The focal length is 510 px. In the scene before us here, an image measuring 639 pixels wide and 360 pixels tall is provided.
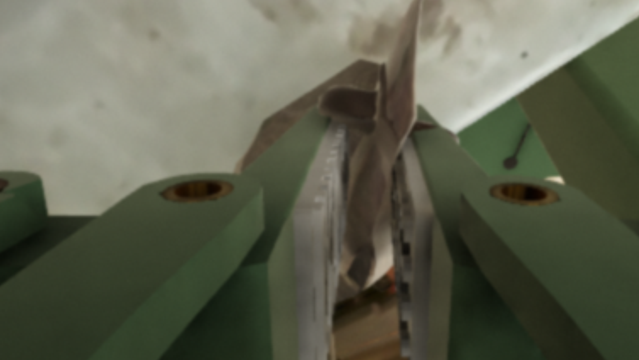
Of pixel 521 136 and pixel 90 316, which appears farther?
pixel 521 136

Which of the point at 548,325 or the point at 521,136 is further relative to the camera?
the point at 521,136

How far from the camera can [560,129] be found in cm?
53.5

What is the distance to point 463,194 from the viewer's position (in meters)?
0.04

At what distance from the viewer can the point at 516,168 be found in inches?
36.86

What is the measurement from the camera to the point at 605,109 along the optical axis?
0.43 m

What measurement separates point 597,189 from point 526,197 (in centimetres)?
48.1

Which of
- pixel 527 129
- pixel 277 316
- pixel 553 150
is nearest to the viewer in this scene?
pixel 277 316

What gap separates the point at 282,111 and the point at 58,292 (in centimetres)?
17.5

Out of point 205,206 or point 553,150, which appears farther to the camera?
point 553,150

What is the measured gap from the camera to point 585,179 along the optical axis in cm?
48.3

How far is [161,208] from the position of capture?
0.04 metres

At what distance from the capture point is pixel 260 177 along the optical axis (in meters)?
0.07

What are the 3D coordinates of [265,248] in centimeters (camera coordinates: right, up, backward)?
(-0.5, -0.6, -4.5)

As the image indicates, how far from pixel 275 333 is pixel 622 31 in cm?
60.3

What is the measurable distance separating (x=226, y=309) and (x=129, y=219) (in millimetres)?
11

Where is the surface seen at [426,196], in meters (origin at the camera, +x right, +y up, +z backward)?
(0.013, -0.002, -0.059)

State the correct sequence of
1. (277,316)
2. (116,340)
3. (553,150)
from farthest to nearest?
(553,150)
(277,316)
(116,340)

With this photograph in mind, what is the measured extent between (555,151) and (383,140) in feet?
1.78

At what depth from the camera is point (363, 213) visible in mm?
104

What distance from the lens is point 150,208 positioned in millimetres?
42

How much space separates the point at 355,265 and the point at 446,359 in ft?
0.33

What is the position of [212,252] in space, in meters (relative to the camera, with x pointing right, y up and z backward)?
(-0.007, -0.005, -0.036)
